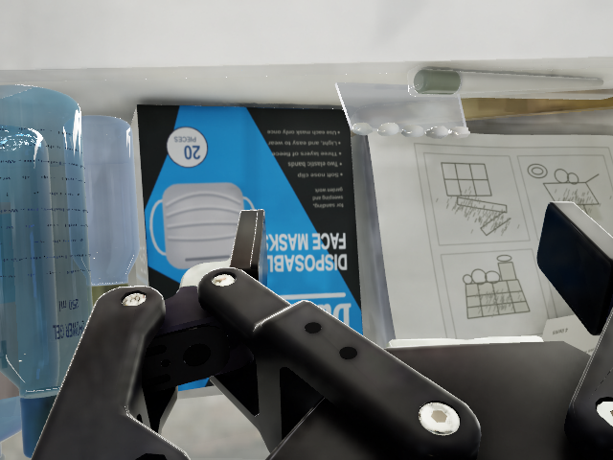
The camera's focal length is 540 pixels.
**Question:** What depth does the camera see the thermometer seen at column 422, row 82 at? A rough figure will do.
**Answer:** 26 cm

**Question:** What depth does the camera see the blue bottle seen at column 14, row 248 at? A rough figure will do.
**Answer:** 25 cm

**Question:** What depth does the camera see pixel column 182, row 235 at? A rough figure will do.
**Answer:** 30 cm

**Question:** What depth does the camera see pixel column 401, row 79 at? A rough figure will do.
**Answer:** 29 cm

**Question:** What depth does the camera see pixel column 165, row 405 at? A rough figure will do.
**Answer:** 12 cm

